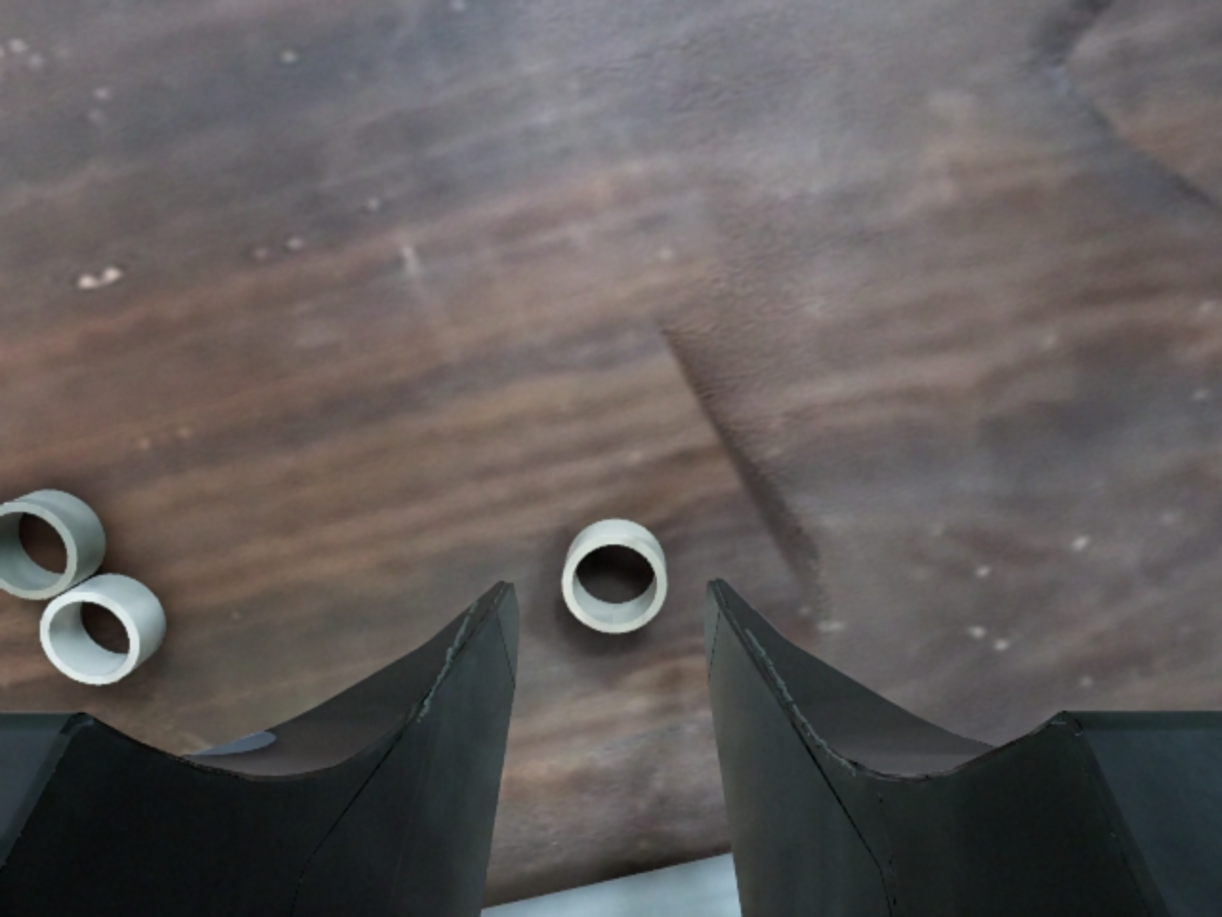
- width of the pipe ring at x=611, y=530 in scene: 21 millimetres
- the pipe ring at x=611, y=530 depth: 164 millimetres
